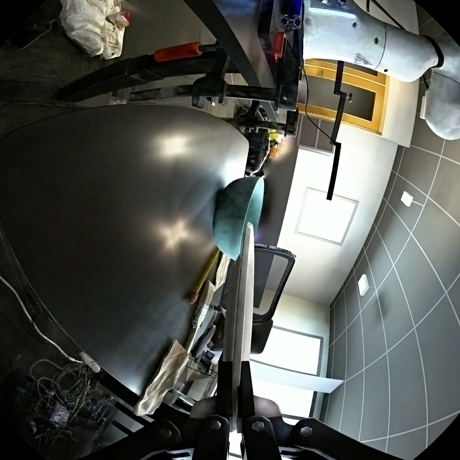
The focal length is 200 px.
Input: am i left of the beige rectangular sheet seen at x=222, y=276
(1) No
(2) Yes
Output: 1
Input: What's the distance between the gripper's fingertips and the beige crumpled sheet seen at x=176, y=363?
(1) 144 millimetres
(2) 302 millimetres
(3) 208 millimetres
(4) 99 millimetres
Output: 2
Input: The paintbrush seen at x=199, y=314 right of the gripper?
(1) No
(2) Yes
Output: 1
Input: How far must you still advance to be level with the paintbrush?
(1) 283 millimetres
(2) 450 millimetres
Output: 1
